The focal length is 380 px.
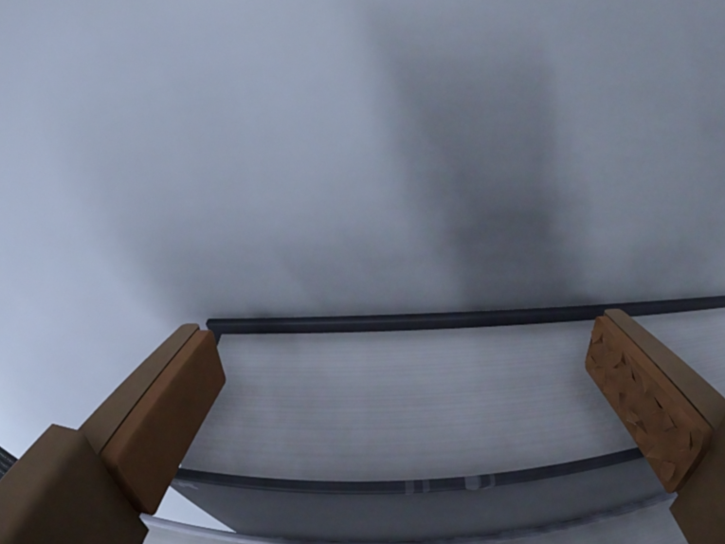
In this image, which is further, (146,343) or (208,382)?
(146,343)

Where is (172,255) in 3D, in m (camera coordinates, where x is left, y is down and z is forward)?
(0.045, -0.004, 0.082)

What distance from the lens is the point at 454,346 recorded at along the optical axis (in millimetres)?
86

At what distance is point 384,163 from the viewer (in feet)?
0.221

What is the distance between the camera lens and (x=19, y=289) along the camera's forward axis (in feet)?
0.303

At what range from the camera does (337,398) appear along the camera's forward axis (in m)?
0.077

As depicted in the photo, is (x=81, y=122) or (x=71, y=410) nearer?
(x=81, y=122)

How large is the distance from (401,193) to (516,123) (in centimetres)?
2.5

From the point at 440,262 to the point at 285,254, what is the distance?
0.033m

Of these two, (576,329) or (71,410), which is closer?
(576,329)

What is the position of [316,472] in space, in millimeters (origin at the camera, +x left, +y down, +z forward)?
(9, 37, 64)

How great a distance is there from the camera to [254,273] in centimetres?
8.5

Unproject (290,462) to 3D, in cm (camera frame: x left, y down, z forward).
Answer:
(1.4, 3.6, 6.6)

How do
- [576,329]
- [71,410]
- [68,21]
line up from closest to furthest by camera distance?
[68,21] → [576,329] → [71,410]

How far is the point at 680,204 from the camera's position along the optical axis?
0.066 metres

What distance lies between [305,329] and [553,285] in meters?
0.061

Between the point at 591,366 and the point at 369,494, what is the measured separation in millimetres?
48

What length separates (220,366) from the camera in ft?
0.231

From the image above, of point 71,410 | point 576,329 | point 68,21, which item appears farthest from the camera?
point 71,410

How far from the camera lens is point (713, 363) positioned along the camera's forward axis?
0.226ft

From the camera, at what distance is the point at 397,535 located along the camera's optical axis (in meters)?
0.081

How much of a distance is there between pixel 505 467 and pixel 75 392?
0.561ft

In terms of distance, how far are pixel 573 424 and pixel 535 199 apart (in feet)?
0.155
